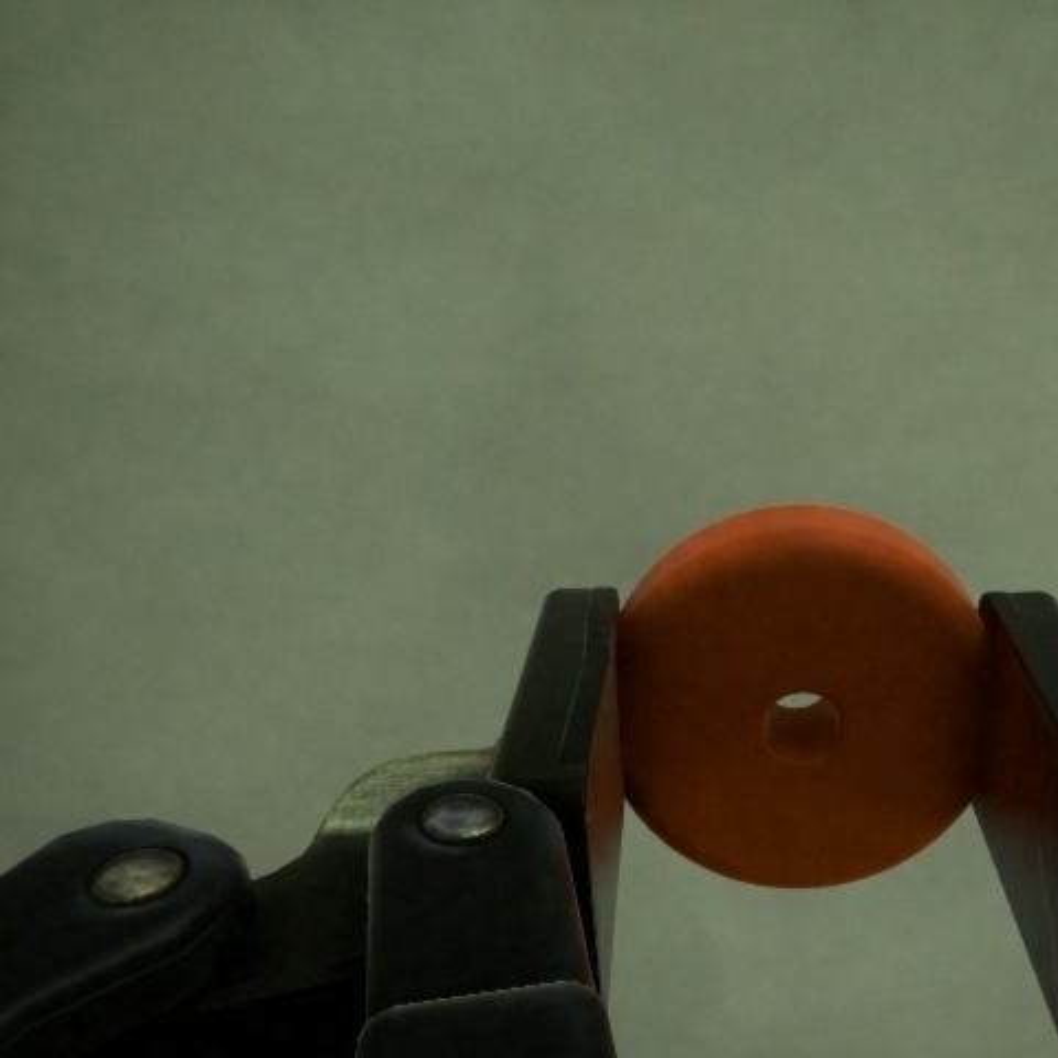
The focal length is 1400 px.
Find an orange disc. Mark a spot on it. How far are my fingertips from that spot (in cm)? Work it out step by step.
Where the fingertips would meet: at (797, 673), depth ≈ 13.4 cm
Orange disc: at (739, 801), depth ≈ 12.9 cm
Ahead = object depth − fingertip depth = 12.9 − 13.4 = -0.5 cm
Right of the fingertips ≈ -0.6 cm
Down from the fingertips ≈ 1.1 cm
Distance = √(ahead² + right² + down²) = √((-0.5)² + (-0.6)² + 1.1²) = 1.3 cm
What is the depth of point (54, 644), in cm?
28.3
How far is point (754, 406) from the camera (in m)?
0.26
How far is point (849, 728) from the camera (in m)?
0.13
